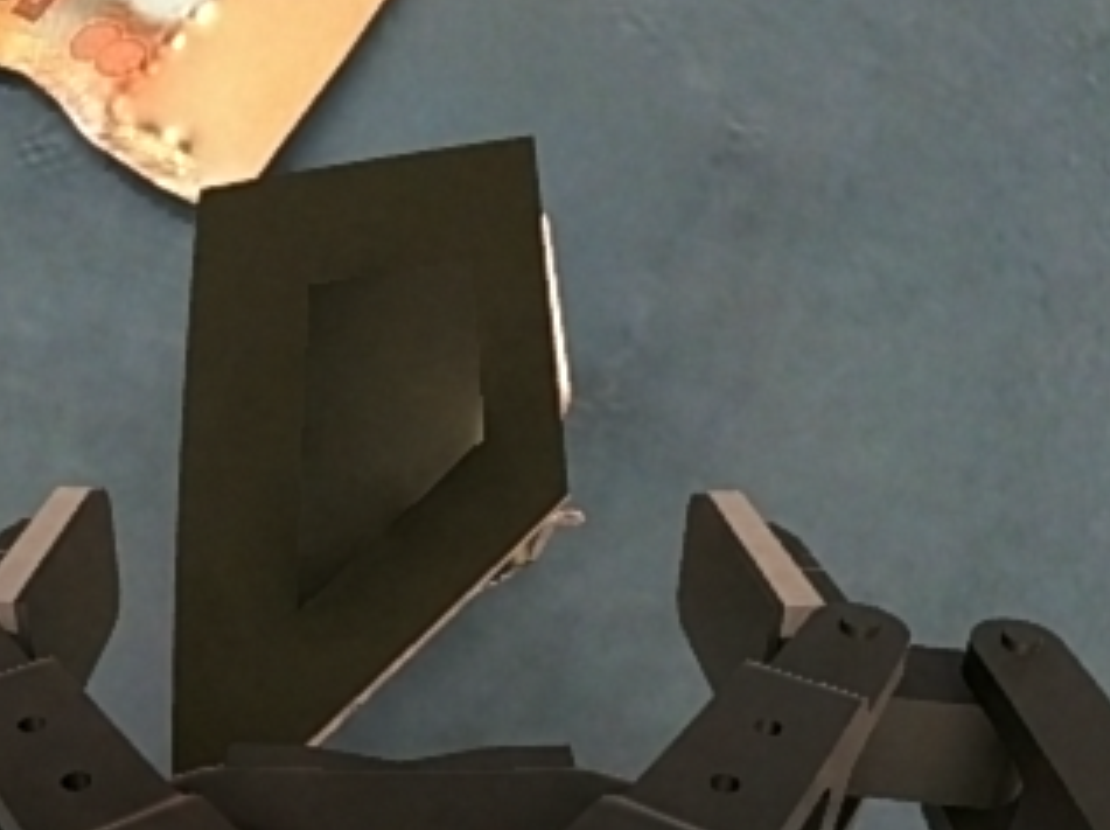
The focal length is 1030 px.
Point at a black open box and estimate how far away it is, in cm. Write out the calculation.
Position in the image: (365, 467)
Edges: (178, 475), (563, 431)
Size in the image = sqrt((563 - 178)^2 + (475 - 431)^2) = 388 px
Real size: about 6.7 cm
Depth = focal length * real size / size in the image = 1030 * 6.7 / 388 = 17.8 cm
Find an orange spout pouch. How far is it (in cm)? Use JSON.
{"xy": [246, 29], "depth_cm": 28.5}
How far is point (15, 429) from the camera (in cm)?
27.9
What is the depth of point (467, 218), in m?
0.187
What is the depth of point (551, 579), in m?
0.269
